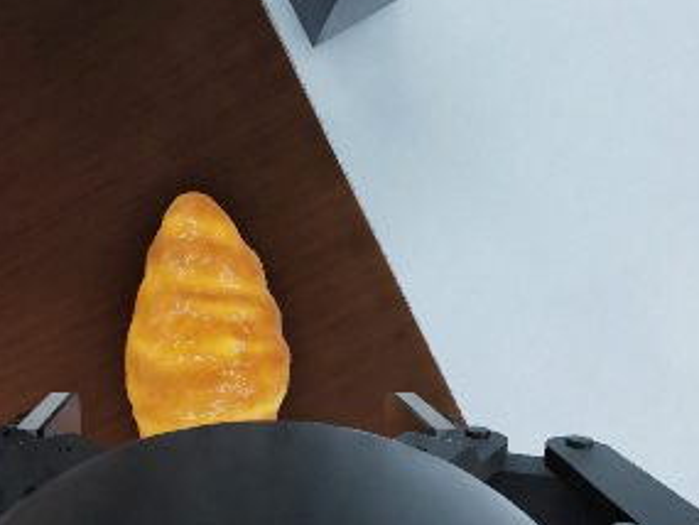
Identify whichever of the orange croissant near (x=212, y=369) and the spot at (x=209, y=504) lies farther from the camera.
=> orange croissant near (x=212, y=369)
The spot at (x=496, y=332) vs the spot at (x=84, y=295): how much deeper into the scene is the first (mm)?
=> 846
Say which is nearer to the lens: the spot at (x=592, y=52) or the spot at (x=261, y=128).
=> spot at (x=261, y=128)
